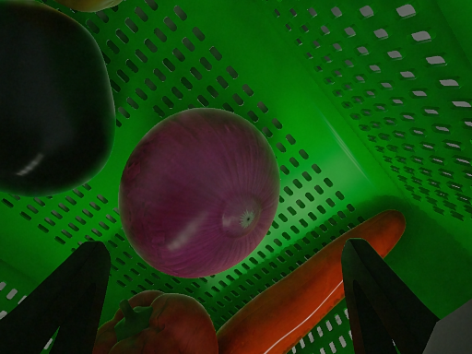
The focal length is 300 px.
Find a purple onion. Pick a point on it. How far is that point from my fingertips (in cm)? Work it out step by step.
Where the fingertips would meet: at (223, 252), depth: about 11.3 cm
Purple onion: at (210, 207), depth: about 10.9 cm
Forward = object depth - fingertip depth = 10.9 - 11.3 = -0.4 cm
Right of the fingertips: about -0.5 cm
Down from the fingertips: about -1.7 cm
Straight-line distance = sqrt(forward^2 + right^2 + down^2) = sqrt((-0.4)^2 + (-0.5)^2 + (-1.7)^2) = 1.8 cm
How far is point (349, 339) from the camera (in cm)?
17.4
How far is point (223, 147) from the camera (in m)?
0.11
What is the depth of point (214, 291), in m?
0.20
